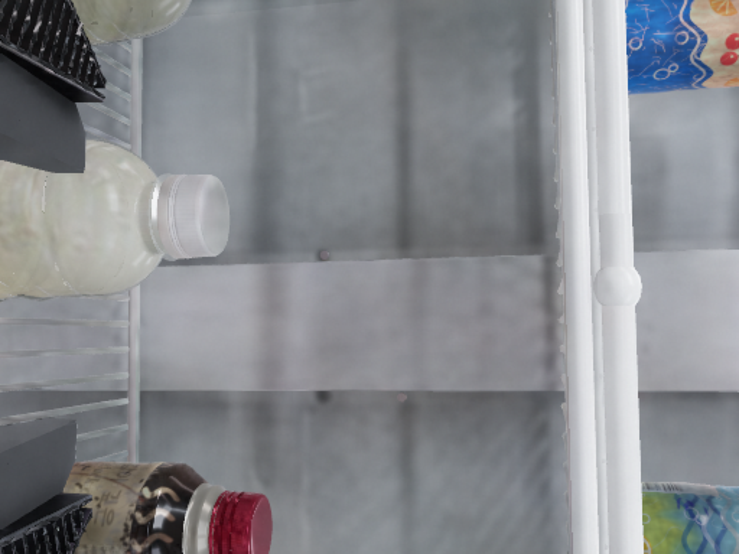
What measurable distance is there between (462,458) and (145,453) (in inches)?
8.66

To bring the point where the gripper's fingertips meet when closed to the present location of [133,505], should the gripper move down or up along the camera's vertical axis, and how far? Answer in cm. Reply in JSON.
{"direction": "down", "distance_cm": 10.0}

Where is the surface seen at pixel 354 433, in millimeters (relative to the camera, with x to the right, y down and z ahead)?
(-10, 103, 543)

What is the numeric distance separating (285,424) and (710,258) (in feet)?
0.94

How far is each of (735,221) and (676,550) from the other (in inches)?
9.97

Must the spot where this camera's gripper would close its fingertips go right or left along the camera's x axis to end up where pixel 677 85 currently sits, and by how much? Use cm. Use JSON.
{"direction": "right", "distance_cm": 20.1}

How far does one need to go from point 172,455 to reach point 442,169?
268mm

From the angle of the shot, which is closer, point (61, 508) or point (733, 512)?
point (61, 508)

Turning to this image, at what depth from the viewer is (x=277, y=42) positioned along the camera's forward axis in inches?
22.54

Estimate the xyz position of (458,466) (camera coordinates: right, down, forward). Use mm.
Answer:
(57, 122, 528)

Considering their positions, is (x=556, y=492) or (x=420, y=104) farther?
(x=420, y=104)

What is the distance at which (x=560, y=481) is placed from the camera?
51.4 cm

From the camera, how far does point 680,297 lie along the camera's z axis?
486 mm

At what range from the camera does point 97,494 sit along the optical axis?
15.08 inches

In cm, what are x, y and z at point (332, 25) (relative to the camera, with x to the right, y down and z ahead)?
(-2.5, -17.3, 56.5)

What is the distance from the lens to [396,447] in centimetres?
53.7

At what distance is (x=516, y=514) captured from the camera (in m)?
0.52

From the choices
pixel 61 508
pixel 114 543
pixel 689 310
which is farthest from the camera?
pixel 689 310

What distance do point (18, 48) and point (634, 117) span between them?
0.44 meters

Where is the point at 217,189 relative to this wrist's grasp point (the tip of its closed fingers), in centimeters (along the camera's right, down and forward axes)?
(1.3, -3.6, 10.5)

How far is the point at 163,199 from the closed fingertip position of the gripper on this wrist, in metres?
0.10

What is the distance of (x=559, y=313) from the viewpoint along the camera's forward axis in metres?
0.50

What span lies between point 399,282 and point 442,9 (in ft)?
0.61

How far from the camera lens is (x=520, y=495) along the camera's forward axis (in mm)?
519

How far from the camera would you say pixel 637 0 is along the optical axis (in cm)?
33.7

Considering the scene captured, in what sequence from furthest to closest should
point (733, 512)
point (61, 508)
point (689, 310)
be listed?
point (689, 310) → point (733, 512) → point (61, 508)
